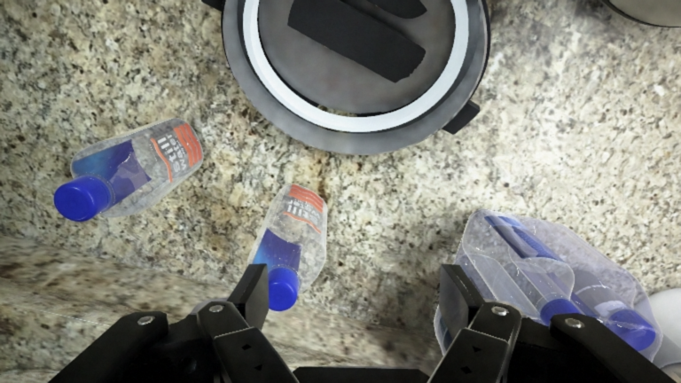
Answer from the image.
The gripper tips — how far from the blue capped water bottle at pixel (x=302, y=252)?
6.2 inches from the fingertips.
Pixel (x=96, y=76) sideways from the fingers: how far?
Approximately 10.6 inches left.
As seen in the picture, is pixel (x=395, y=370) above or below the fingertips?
In the picture, pixel (x=395, y=370) is below the fingertips.
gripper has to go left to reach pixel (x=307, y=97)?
yep
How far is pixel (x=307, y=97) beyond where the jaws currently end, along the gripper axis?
Roughly 10.3 inches ahead of the tips.
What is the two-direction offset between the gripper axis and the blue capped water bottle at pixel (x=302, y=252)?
Go 1.5 inches left and 1.6 inches down.
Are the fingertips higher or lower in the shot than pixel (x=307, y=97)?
The fingertips are lower in the shot.
